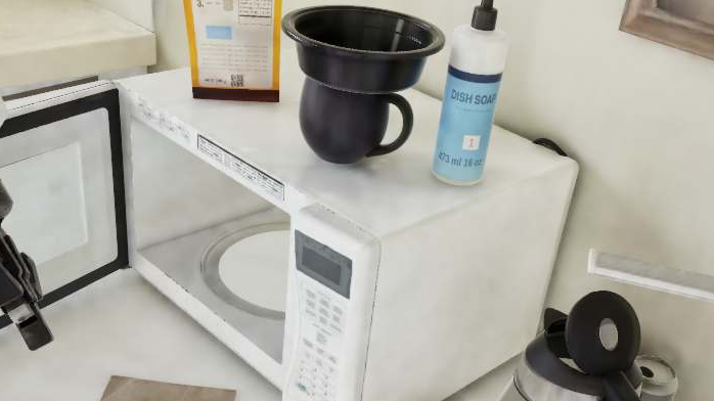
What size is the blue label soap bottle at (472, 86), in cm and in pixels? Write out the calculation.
Real size ≈ 17.5 cm
Edges: (456, 185), (482, 30)
Size in pixels = √((482 − 456)² + (185 − 30)²) = 157 px
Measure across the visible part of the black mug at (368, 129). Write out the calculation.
Real size ≈ 12.9 cm
Edges: (298, 115), (408, 137)
Size in pixels = √((408 − 298)² + (137 − 115)²) = 112 px
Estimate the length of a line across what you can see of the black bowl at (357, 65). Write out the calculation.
Real size ≈ 14.4 cm
Edges: (295, 42), (429, 56)
Size in pixels = √((429 − 295)² + (56 − 42)²) = 135 px
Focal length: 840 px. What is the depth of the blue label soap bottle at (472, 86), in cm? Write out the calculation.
Distance from the camera = focal length × real size ÷ size in pixels = 840 × 17.5 ÷ 157 = 93.6 cm
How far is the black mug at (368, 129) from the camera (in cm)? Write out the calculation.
Distance from the camera = focal length × real size ÷ size in pixels = 840 × 12.9 ÷ 112 = 96.8 cm
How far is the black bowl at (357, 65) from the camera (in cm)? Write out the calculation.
Distance from the camera = focal length × real size ÷ size in pixels = 840 × 14.4 ÷ 135 = 89.6 cm
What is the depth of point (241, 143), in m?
1.014
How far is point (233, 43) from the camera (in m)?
1.100
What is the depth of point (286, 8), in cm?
139.9
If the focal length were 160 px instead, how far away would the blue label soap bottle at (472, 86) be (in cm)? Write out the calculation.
Distance from the camera = focal length × real size ÷ size in pixels = 160 × 17.5 ÷ 157 = 17.8 cm
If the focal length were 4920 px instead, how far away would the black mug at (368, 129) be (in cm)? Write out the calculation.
Distance from the camera = focal length × real size ÷ size in pixels = 4920 × 12.9 ÷ 112 = 566.7 cm
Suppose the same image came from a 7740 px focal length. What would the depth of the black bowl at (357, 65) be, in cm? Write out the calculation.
Distance from the camera = focal length × real size ÷ size in pixels = 7740 × 14.4 ÷ 135 = 825.6 cm
